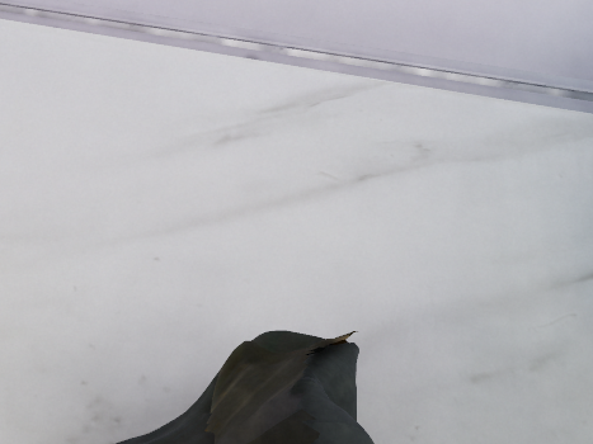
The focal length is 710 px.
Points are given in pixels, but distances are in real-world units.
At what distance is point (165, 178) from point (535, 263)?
0.18m

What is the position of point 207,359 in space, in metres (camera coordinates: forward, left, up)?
(0.292, 0.037, -0.058)

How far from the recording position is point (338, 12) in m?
0.45

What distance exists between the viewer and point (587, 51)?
46.4cm

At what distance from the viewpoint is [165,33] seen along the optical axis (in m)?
0.46

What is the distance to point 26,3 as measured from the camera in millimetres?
445

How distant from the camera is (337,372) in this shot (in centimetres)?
17.5

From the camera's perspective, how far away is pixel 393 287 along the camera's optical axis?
334mm

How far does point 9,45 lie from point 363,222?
0.23 metres

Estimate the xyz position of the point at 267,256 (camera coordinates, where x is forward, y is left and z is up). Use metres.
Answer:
(0.333, 0.014, -0.017)

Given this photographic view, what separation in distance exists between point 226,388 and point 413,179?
232 mm

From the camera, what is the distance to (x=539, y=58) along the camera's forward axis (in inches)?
18.47

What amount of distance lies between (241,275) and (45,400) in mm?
105

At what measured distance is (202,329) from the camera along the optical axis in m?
0.30

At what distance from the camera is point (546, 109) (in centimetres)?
43.1

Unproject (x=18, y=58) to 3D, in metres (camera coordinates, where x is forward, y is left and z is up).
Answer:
(0.394, 0.157, 0.092)

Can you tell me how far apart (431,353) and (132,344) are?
128 mm
